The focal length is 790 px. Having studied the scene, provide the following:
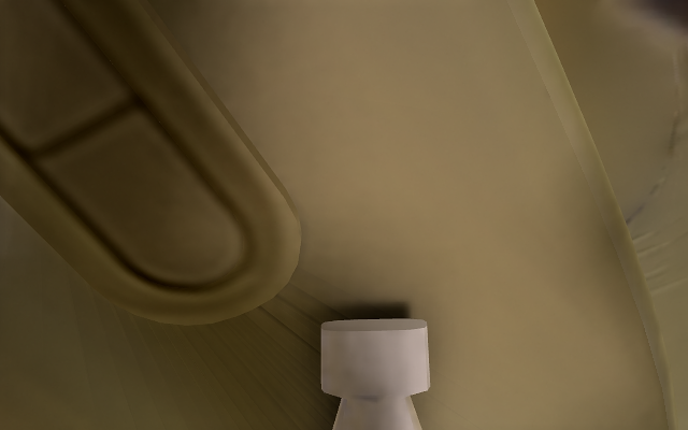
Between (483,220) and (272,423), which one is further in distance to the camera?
(272,423)

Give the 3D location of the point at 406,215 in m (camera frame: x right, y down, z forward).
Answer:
(0.012, 0.000, 0.146)

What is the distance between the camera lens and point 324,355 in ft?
0.500

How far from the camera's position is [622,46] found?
2.750 ft

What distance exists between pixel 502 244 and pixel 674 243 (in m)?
0.507

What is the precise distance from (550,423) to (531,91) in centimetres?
8.4

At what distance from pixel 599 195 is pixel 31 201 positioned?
107 mm

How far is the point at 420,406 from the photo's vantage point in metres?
0.178

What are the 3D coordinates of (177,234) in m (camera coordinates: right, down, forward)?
(-0.031, 0.004, 0.145)

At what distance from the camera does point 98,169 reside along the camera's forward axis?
5.38 inches

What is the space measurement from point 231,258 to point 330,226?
0.020 meters

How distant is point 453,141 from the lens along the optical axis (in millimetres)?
138

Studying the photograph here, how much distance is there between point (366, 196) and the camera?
0.469 feet

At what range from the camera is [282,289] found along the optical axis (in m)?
0.157

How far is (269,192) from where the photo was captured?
0.457 ft

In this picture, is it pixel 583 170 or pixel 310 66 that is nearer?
pixel 310 66
